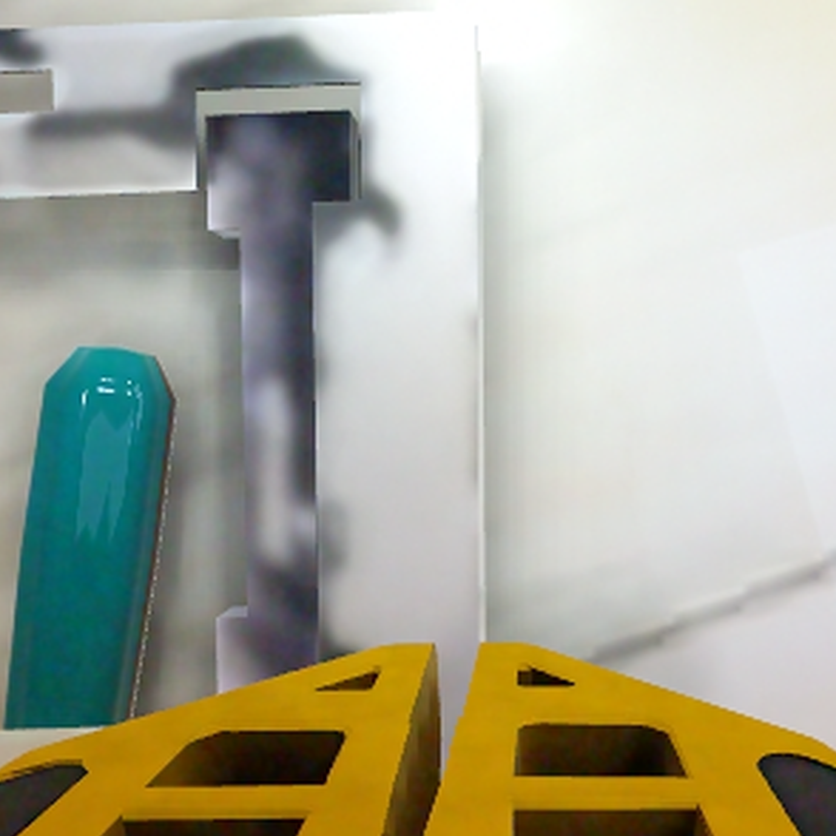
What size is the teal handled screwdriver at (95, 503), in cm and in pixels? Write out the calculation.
Real size ~ 6.3 cm
Edge pixels: (67, 727), (115, 347)
Size in the image = sqrt((115 - 67)**2 + (727 - 347)**2) = 383 px
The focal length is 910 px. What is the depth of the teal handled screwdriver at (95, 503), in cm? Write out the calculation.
Distance from the camera = focal length * real size / size in the image = 910 * 6.3 / 383 = 15.0 cm
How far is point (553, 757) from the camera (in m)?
0.07
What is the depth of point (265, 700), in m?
0.07
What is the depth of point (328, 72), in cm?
14.6
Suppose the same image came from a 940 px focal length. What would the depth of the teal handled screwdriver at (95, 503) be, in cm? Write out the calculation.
Distance from the camera = focal length * real size / size in the image = 940 * 6.3 / 383 = 15.5 cm
